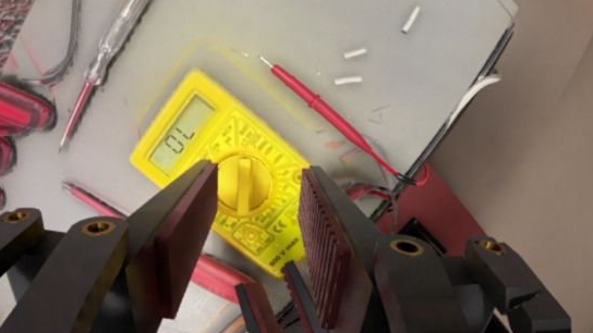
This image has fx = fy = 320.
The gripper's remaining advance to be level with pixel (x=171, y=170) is 2.3 in.
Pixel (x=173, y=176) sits 3.1 in from the gripper's fingertips.
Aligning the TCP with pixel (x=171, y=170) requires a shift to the left.
